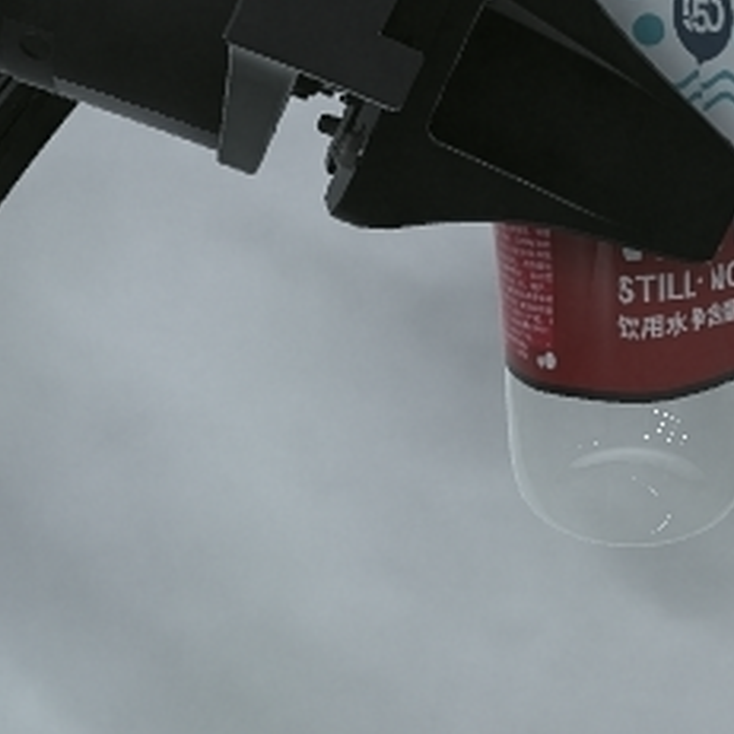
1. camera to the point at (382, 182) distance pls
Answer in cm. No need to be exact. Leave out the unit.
10
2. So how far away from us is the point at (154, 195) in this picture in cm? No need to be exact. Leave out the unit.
35
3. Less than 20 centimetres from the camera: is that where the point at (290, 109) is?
No.
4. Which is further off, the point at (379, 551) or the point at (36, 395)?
point at (36, 395)
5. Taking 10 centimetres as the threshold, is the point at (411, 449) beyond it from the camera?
Yes.
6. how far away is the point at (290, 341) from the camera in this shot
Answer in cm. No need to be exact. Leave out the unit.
29
